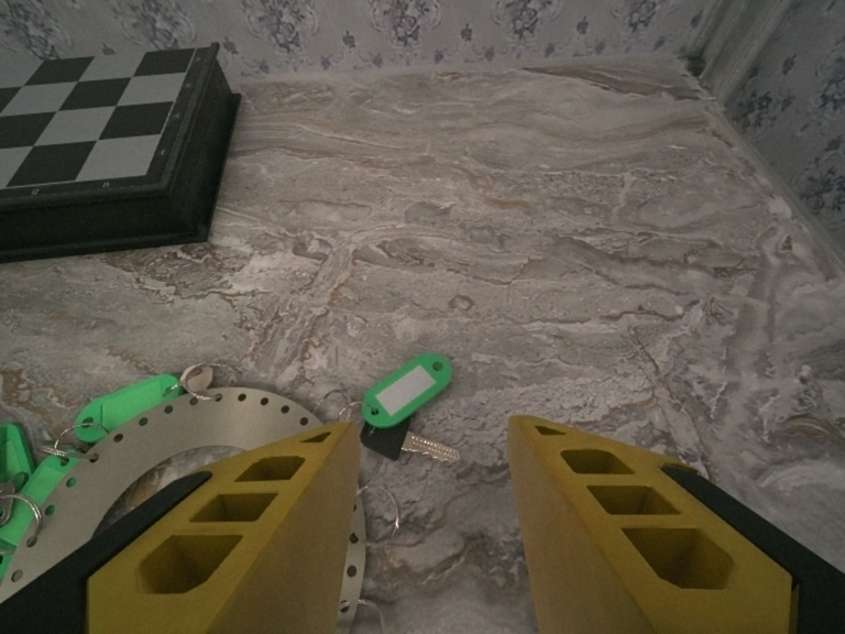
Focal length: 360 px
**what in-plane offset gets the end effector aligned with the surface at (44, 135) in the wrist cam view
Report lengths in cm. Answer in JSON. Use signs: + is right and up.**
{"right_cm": -25.3, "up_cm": 6.9}

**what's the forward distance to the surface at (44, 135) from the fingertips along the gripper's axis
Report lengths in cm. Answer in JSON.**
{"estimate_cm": 18.6}

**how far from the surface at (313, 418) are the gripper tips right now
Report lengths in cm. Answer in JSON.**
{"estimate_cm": 9.5}

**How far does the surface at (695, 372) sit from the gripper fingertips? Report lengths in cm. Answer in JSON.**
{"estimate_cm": 16.6}

